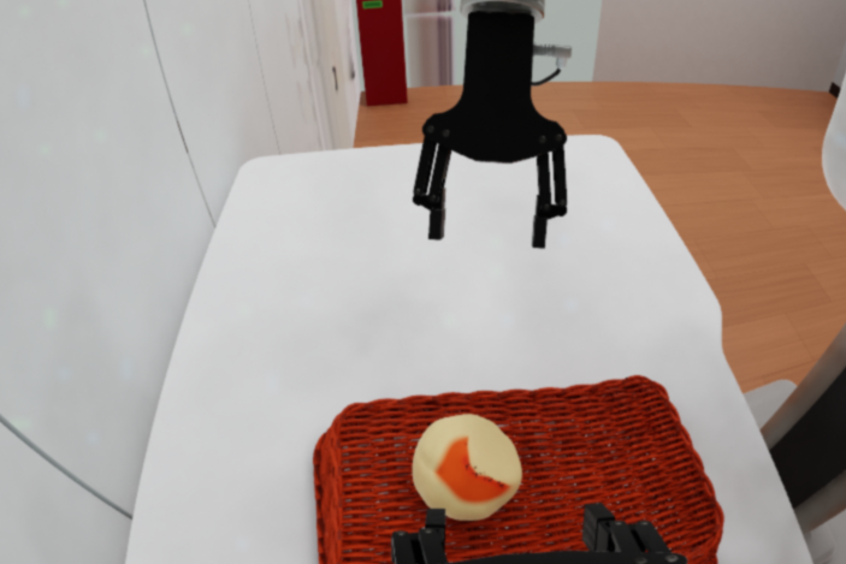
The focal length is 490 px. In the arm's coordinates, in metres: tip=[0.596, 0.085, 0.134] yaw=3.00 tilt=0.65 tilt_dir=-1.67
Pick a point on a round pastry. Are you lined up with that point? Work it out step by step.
Round pastry: pixel (454, 465)
Where the gripper would land if lowered straight down: (503, 557)
Offset right in the picture ≈ -0.027 m
Offset up in the picture ≈ 0.038 m
Picture right, in the arm's axes = (cos(yaw), sin(yaw)) = (cos(3.00), sin(3.00)) = (-0.990, 0.141)
Picture up, in the arm's axes = (-sin(yaw), cos(yaw)) = (-0.141, -0.990)
Move = offset right * picture right + offset up * picture up = -0.027 * (-0.990, 0.141) + 0.038 * (-0.141, -0.990) = (0.021, -0.041) m
Target = tip + move = (0.596, 0.085) + (0.021, -0.041) = (0.617, 0.044) m
Length of the move = sqrt(0.021^2 + (-0.041)^2) = 0.046 m
Lined up (within 0.02 m)? 0.046 >= 0.02, so no
